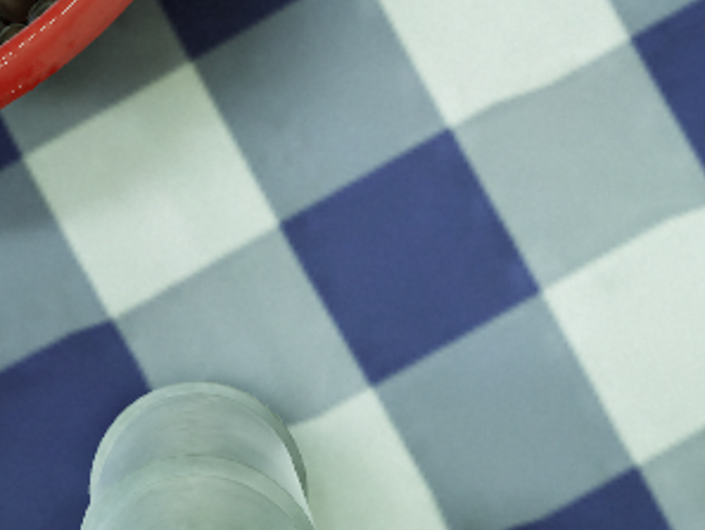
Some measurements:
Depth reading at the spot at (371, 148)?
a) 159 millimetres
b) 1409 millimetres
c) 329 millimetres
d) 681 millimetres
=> a
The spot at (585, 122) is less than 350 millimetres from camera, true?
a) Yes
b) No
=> a
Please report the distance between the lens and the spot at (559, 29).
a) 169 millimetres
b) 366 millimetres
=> a
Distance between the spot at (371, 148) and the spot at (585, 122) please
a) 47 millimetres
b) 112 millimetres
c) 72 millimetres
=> a
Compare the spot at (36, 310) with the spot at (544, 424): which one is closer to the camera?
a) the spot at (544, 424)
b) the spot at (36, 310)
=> b
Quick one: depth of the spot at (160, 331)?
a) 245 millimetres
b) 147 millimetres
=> b
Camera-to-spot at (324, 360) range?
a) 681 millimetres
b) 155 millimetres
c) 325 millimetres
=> b
